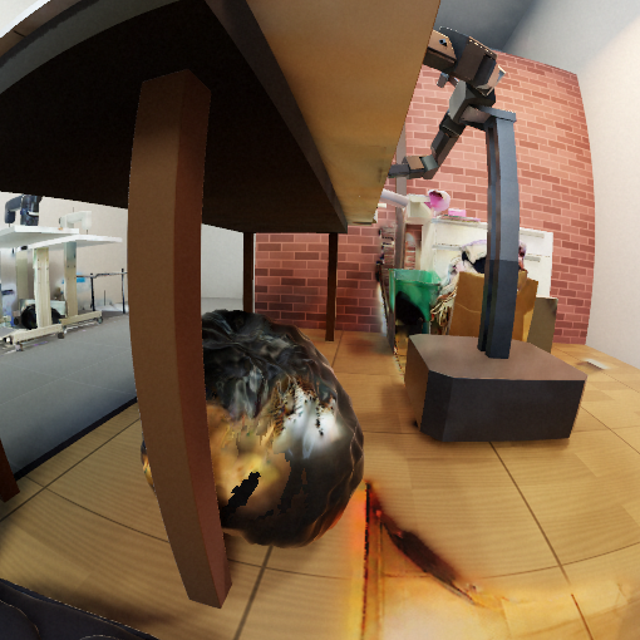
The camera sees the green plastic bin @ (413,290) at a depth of 185 cm.
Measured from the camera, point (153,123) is 27 cm away.
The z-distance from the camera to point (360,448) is 54 cm.
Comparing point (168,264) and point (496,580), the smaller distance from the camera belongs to point (168,264).
